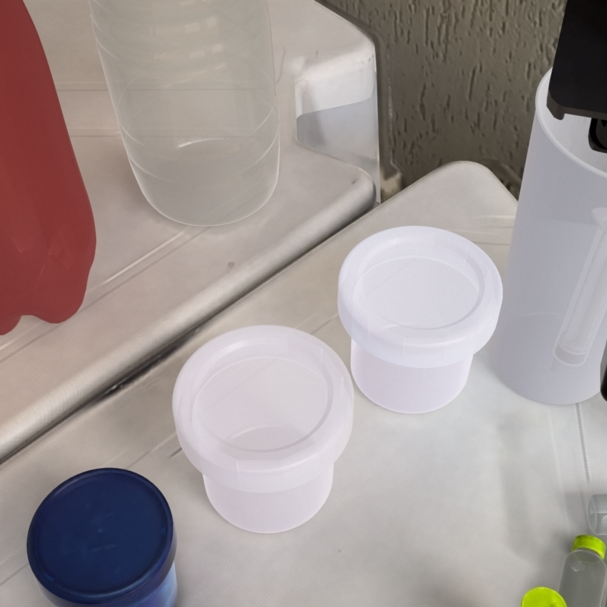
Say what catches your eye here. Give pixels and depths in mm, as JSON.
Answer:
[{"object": "big clear water bottle", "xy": [218, 93], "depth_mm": 512}]

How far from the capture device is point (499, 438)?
49.9 cm

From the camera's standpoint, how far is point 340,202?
616mm

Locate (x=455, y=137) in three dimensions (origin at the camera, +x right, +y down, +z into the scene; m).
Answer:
(0.137, -0.149, 0.874)

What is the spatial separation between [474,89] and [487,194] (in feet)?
0.752

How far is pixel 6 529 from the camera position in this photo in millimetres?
469

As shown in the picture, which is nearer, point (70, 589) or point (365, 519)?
point (70, 589)

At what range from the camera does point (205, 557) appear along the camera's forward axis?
0.458 meters

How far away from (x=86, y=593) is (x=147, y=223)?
0.279 m

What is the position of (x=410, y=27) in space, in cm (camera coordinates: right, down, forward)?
(9.3, -23.8, 83.8)

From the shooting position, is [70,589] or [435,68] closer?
[70,589]

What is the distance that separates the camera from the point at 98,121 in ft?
2.213

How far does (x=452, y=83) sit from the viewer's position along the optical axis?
2.752ft

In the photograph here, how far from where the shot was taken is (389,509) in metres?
0.473

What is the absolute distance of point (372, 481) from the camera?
0.484m

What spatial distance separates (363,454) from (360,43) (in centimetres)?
36.2

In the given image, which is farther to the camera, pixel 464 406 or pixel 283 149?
pixel 283 149

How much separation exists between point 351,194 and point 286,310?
0.104 meters
